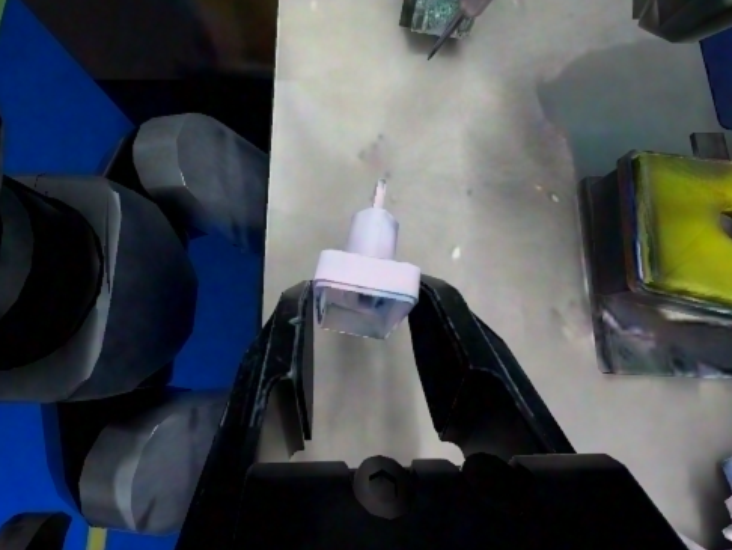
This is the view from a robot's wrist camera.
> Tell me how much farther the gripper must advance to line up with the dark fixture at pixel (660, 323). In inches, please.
Roughly 0.5 inches ahead of the tips.
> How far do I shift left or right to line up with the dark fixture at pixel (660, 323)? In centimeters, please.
14.9 centimeters to the right, approximately.
